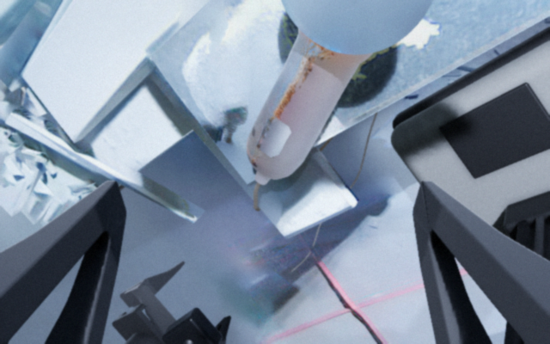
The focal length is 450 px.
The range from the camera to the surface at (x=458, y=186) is 1074 millimeters.
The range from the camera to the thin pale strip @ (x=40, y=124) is 778 millimeters.
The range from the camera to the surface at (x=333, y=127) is 486 millimeters.
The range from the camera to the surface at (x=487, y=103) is 942 millimeters.
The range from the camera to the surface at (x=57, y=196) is 889 millimeters.
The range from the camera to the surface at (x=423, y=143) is 1061 millimeters.
